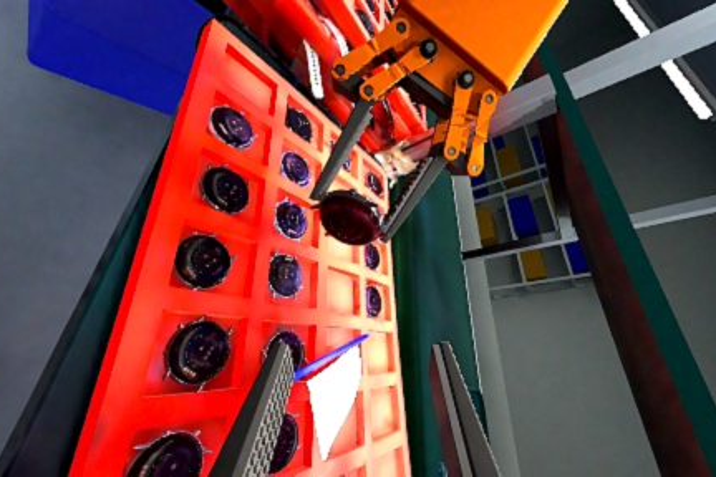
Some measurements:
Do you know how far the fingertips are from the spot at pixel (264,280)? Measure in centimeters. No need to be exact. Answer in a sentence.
The gap between the jaw tips and the spot at pixel (264,280) is about 15 centimeters.
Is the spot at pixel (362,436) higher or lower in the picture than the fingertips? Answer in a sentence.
The spot at pixel (362,436) is lower in the picture.
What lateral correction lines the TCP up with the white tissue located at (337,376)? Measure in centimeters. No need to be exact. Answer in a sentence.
The off-center distance of the white tissue located at (337,376) from the gripper centerline is 3 centimeters to the left.
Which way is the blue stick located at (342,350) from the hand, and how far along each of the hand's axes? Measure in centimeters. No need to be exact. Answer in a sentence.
From the current fingertip position, the blue stick located at (342,350) is reached by moving 3 centimeters to the left, 14 centimeters down and 12 centimeters forward.
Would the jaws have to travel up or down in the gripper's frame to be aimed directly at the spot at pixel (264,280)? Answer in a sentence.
For pointing at the spot at pixel (264,280), the required vertical shift in the end effector's frame is down.
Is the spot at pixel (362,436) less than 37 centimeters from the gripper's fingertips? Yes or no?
yes
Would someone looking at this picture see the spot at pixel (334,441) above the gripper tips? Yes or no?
No.
